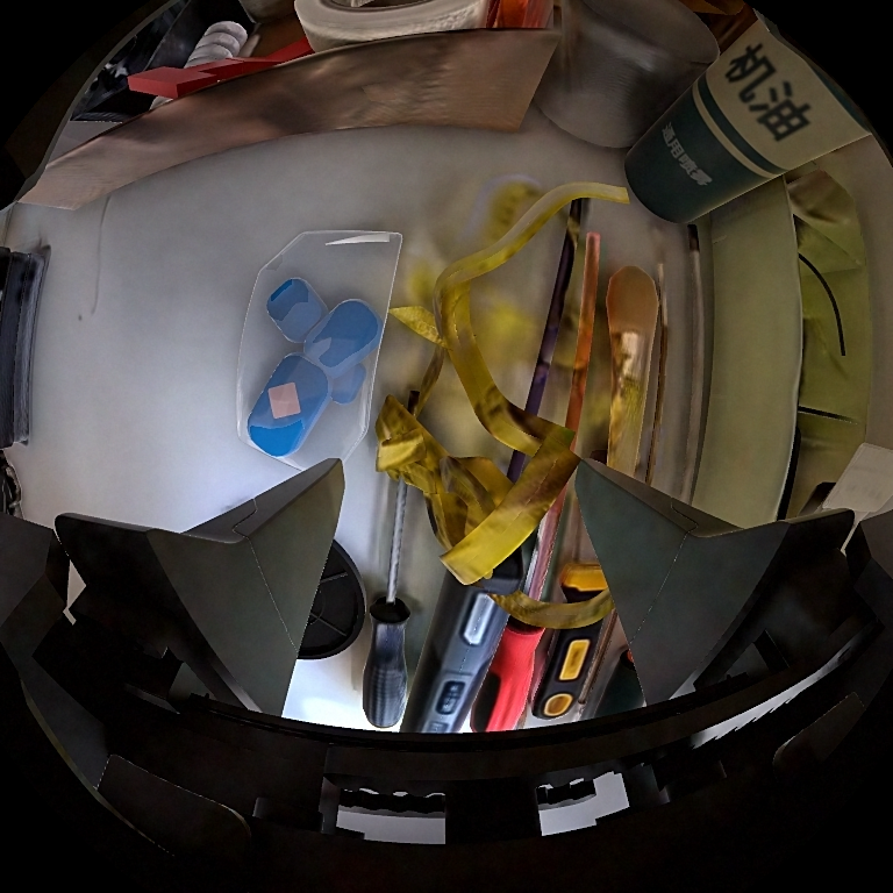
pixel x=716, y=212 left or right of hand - right
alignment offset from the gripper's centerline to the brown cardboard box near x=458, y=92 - 1 millimeter right; 139 millimeters up
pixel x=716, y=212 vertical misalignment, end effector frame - 111 millimeters up
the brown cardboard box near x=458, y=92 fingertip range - 149 millimeters
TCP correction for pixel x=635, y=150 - 86 millimeters right; 131 millimeters up
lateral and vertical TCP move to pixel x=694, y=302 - 115 millimeters right; 57 millimeters up
